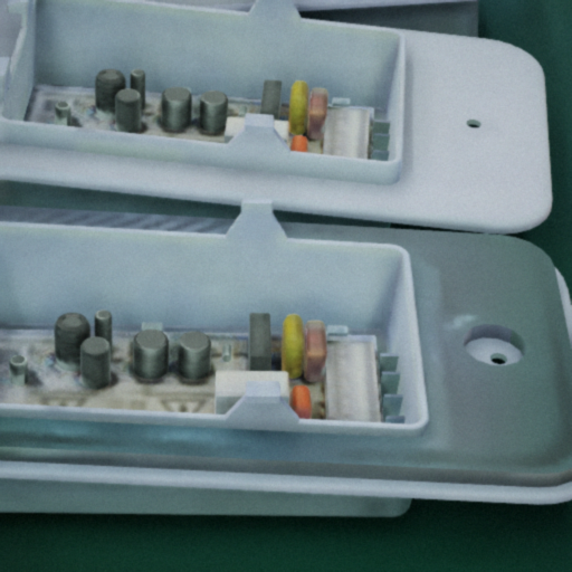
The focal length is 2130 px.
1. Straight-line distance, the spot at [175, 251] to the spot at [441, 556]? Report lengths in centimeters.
Approx. 11.2cm.
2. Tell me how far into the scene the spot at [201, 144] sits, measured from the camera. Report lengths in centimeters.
Approx. 60.9cm.
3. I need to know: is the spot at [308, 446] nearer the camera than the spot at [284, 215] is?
Yes.
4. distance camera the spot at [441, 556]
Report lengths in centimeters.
Approx. 53.3cm.
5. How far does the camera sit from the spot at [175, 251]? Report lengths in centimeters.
Approx. 57.7cm.
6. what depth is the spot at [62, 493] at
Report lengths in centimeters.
Approx. 53.1cm.
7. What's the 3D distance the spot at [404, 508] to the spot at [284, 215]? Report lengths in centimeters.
Approx. 11.8cm.
